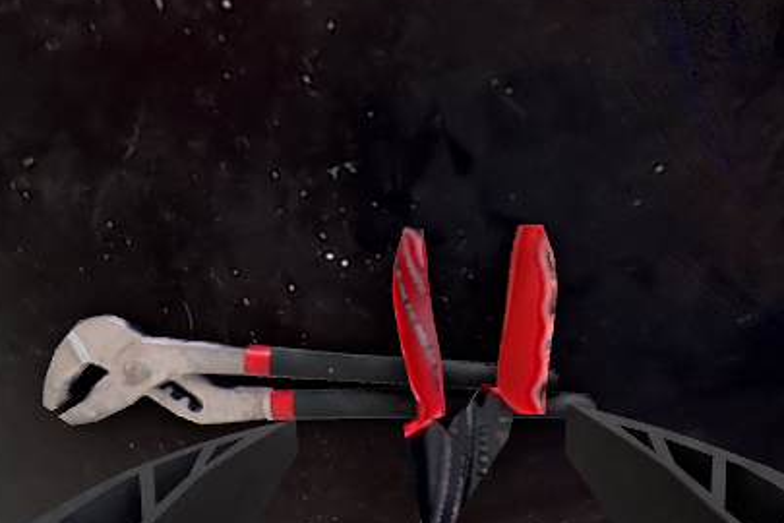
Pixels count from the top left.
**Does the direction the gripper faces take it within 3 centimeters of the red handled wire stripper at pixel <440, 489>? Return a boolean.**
False

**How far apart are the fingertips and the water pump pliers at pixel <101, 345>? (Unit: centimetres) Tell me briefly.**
About 16.3 centimeters.

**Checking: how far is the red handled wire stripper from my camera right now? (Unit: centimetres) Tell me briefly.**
I'd say 16.8 centimeters.

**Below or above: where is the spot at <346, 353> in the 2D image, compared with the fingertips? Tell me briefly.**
The spot at <346, 353> appears above the fingertips in the 2D image.

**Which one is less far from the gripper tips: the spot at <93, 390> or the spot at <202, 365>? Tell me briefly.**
That's the spot at <202, 365>.

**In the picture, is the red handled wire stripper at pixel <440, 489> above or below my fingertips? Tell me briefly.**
The red handled wire stripper at pixel <440, 489> appears below the fingertips in the picture.

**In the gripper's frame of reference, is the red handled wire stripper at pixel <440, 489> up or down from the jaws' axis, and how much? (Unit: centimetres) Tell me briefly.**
Move the gripper 4.7 centimeters down.

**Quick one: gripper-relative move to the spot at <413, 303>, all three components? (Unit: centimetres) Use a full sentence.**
The spot at <413, 303> is 0.5 centimeters to the left, 2.8 centimeters up and 5.2 centimeters forward.

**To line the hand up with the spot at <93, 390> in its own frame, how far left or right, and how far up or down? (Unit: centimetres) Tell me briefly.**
You'd move 15.3 centimeters to the left and 1.6 centimeters down.

